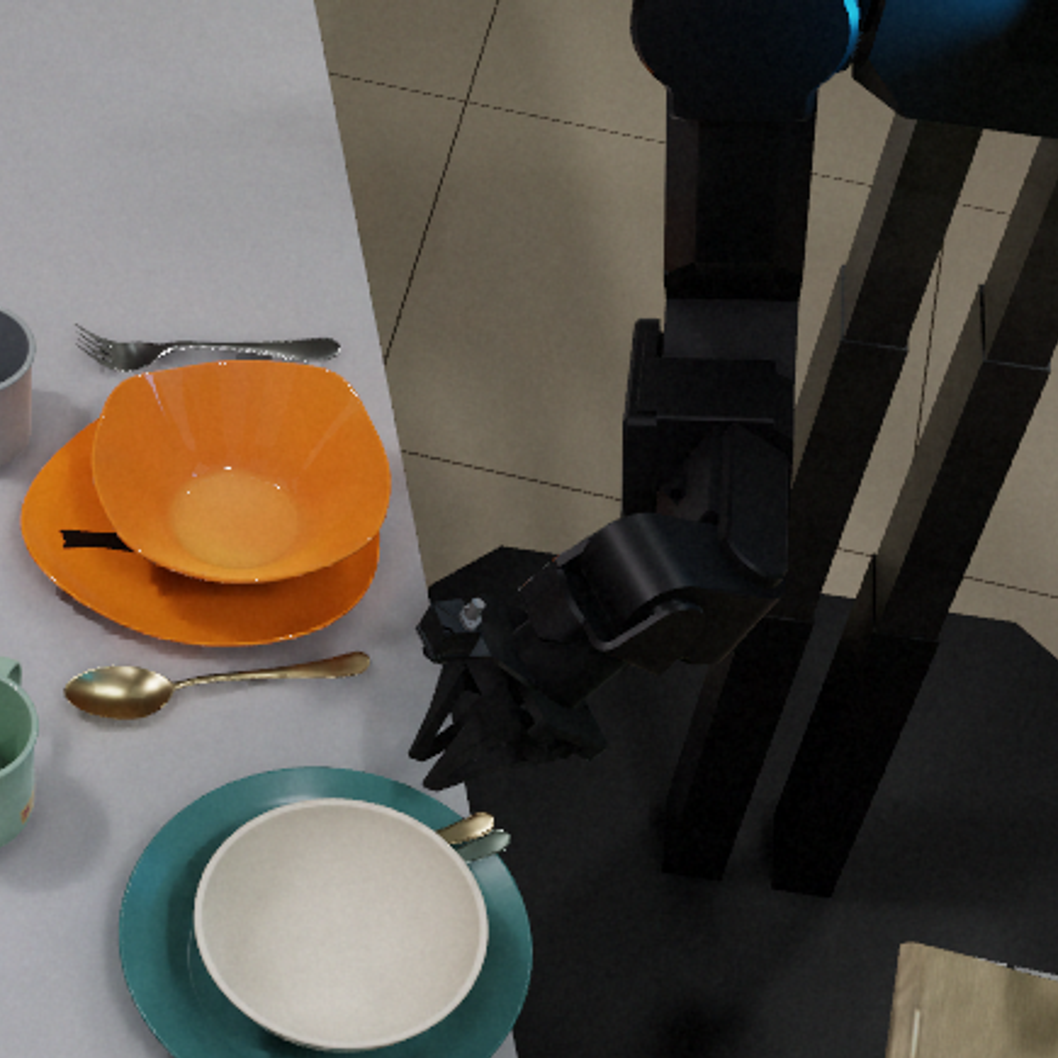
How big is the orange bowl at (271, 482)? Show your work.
Physical size ≈ 19.8 cm
Opposite edges: (93, 471), (390, 471)
Size in the image = 390 − 93 = 297 px
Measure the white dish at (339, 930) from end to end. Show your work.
Physical size ≈ 16.3 cm
Opposite edges: (243, 825), (438, 1021)
Size in the image = √((438 − 243)² + (1021 − 825)²) = 276 px
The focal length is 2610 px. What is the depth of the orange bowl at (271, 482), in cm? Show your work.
Depth = focal length × physical size ÷ size in the image = 2610 × 19.8 ÷ 297 = 174.0 cm
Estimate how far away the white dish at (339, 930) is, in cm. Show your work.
Depth = focal length × physical size ÷ size in the image = 2610 × 16.3 ÷ 276 = 154.1 cm
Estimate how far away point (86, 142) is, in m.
2.015
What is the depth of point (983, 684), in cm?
238.1
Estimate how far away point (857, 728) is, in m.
2.046
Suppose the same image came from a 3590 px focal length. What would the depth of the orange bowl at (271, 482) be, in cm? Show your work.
Depth = focal length × physical size ÷ size in the image = 3590 × 19.8 ÷ 297 = 239.3 cm
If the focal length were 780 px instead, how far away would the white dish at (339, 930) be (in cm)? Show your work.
Depth = focal length × physical size ÷ size in the image = 780 × 16.3 ÷ 276 = 46.1 cm
